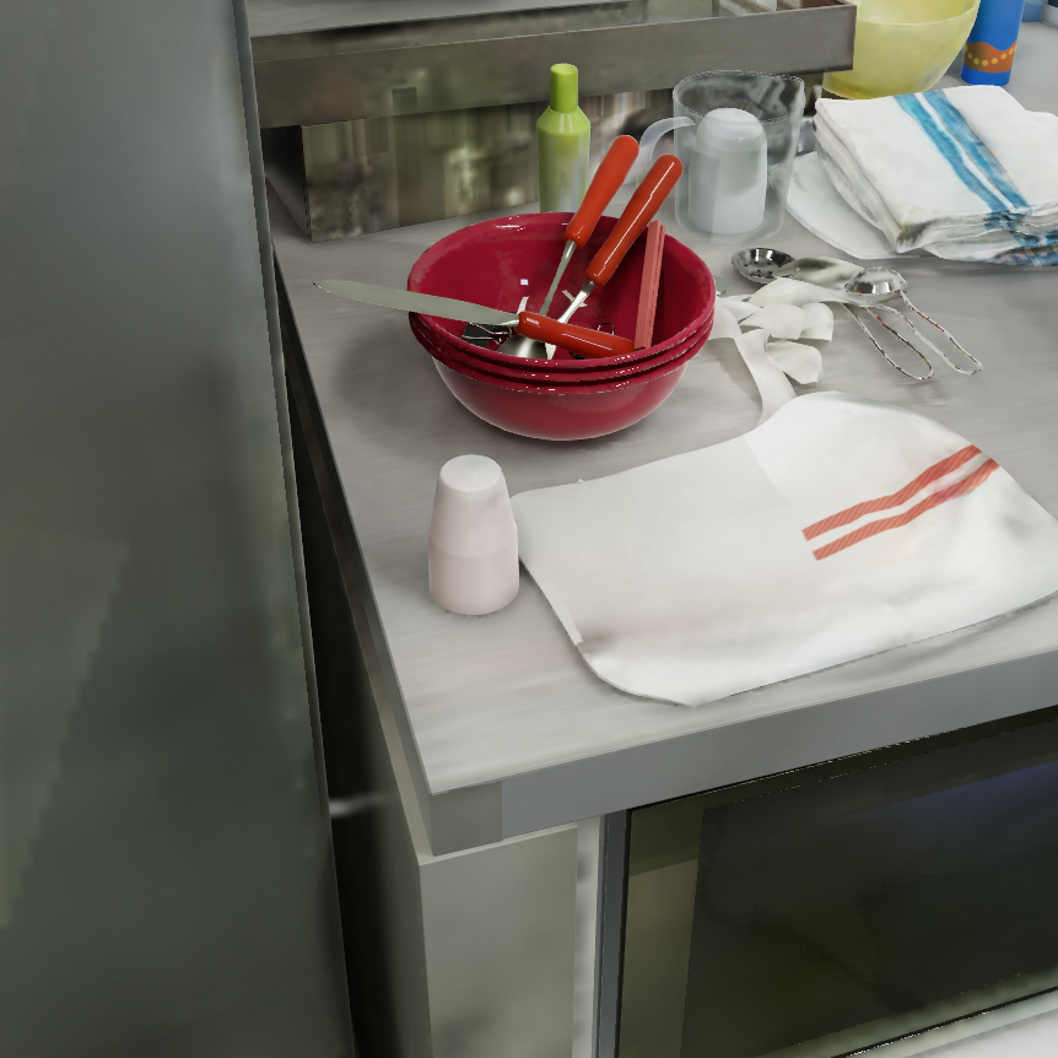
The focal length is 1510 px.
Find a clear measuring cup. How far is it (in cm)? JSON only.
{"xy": [733, 201], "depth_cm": 96.7}
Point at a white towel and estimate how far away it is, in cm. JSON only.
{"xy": [657, 581], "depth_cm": 71.2}
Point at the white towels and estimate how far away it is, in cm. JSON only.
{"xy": [954, 169], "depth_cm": 98.5}
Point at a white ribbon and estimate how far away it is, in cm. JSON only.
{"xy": [807, 289], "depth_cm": 89.7}
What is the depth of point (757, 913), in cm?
80.3
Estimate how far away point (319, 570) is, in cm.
92.8
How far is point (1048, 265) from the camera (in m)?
0.975
